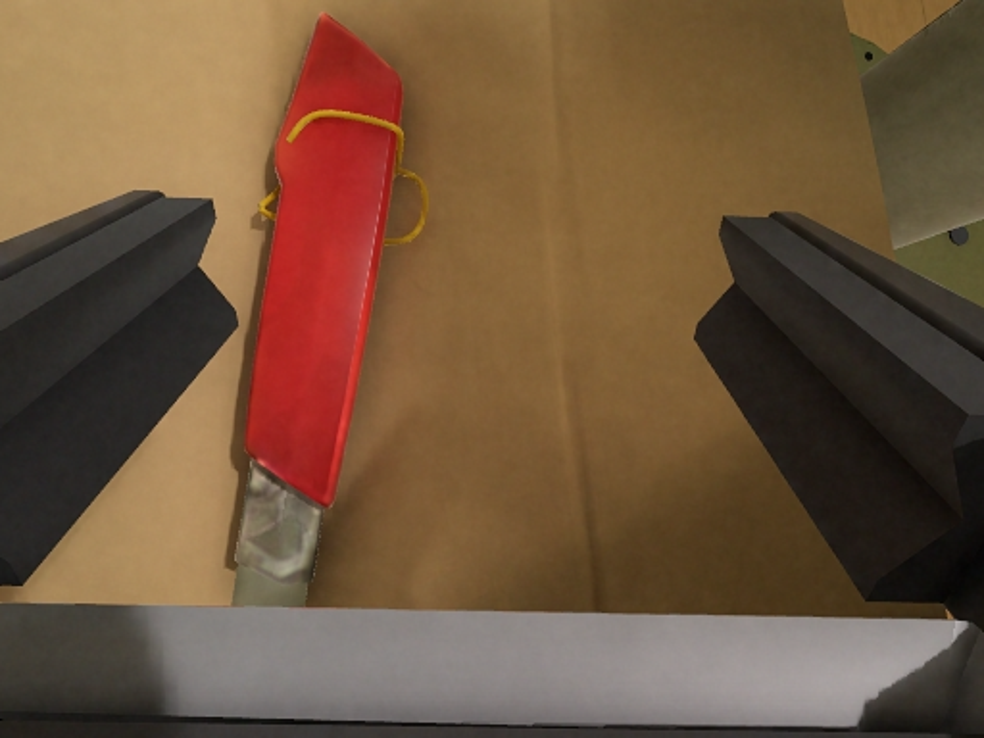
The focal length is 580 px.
In the tool frame, point <312, 87> is offset from the fingertips by 4.4 cm to the left, 2.0 cm up and 7.0 cm forward.
In the tool frame, the red utility knife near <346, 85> is offset from the fingertips by 3.5 cm to the left, 2.1 cm up and 7.1 cm forward.
The separation between the fingertips and point <531, 241> measures 7.4 cm.
Measured along the approach axis, the fingertips are short of point <667, 175> by 9.0 cm.
Centering the tool tip on point <667, 175> calls for a sideways translation of 6.1 cm to the right.
